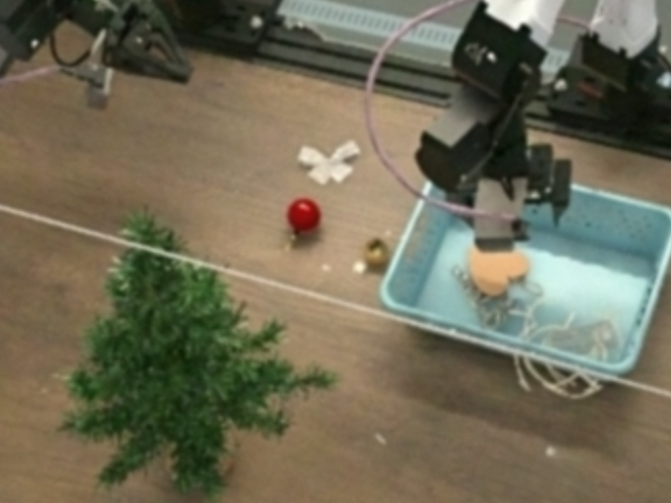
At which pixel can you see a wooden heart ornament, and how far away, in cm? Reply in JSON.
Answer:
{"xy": [493, 274], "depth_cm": 142.1}

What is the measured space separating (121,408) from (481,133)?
1.500 ft

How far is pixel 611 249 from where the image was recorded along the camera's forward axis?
1.419 meters

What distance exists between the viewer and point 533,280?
1.417m

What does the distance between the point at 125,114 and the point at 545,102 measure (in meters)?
0.578

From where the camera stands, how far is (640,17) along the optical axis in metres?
1.323

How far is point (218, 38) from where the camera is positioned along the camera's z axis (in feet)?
5.494

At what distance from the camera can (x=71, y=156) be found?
164.5 cm

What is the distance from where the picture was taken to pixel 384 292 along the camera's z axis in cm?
134.9

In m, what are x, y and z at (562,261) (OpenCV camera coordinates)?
(0.278, 0.012, 1.423)

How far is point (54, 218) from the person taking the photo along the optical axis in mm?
1595

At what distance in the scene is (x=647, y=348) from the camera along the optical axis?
1346 millimetres

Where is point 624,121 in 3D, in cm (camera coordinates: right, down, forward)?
(36.4, -16.4, 147.3)
